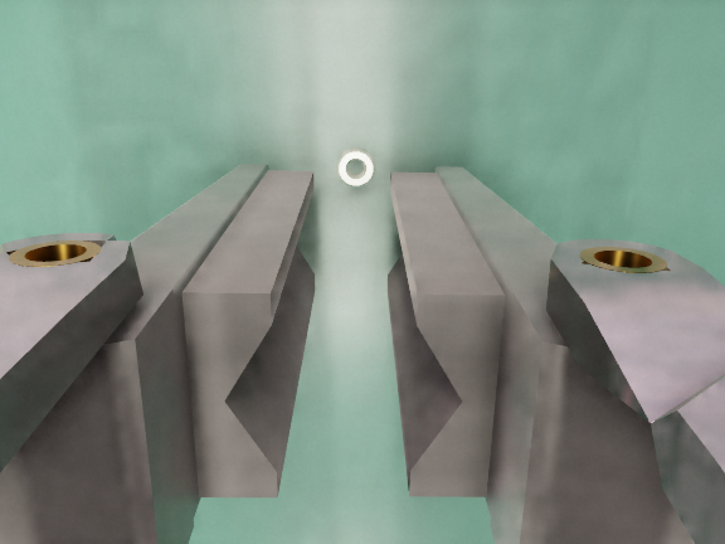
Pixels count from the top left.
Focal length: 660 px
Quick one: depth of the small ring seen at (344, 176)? Around 4.4 inches
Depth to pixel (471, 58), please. Around 4.2 inches
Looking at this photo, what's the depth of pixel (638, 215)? Around 4.6 inches
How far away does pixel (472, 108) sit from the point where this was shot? Around 4.3 inches
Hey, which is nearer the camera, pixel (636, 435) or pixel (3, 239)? Pixel (636, 435)
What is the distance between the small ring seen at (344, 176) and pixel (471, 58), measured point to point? Around 1.1 inches
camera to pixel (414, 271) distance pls Around 2.4 inches
